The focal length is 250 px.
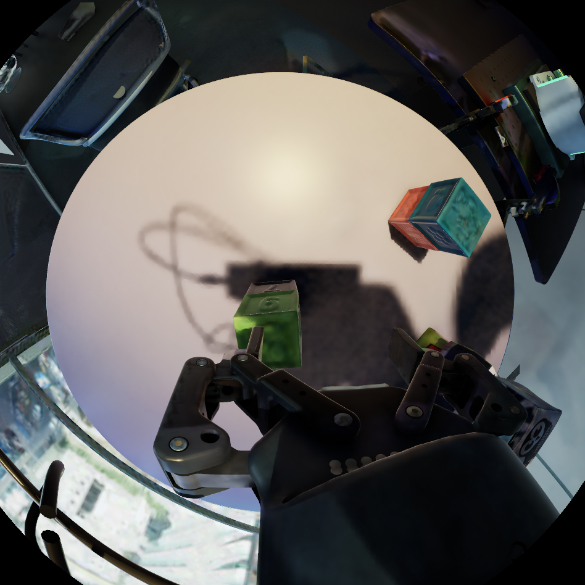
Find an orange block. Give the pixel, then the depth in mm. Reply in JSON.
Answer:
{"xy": [411, 195], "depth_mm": 260}

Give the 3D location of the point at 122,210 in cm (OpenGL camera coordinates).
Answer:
(-22.5, 10.9, -26.0)

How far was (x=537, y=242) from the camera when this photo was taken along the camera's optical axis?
0.328 metres

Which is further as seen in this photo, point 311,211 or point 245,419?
point 245,419

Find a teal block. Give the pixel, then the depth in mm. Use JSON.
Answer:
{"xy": [465, 215], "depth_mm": 178}

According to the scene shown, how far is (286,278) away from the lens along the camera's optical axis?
299 mm

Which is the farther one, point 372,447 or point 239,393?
point 239,393

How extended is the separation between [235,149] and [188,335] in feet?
0.817

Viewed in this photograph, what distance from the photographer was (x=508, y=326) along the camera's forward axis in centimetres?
34.6

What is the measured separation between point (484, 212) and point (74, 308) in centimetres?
56.8

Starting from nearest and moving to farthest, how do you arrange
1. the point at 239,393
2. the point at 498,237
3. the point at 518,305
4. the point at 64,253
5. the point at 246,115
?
the point at 239,393
the point at 246,115
the point at 64,253
the point at 498,237
the point at 518,305

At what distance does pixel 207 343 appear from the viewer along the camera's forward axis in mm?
319

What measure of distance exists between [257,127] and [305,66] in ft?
3.240

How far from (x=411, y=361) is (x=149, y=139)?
14.27 inches

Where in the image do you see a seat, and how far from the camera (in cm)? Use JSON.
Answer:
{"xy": [86, 100], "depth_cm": 33.1}

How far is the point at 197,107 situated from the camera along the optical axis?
0.753ft

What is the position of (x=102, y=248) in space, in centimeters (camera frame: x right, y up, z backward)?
(-26.8, 6.2, -27.2)

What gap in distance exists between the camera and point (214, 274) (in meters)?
0.293

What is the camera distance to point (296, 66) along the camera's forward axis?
1.026 meters

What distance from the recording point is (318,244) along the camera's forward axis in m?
0.289
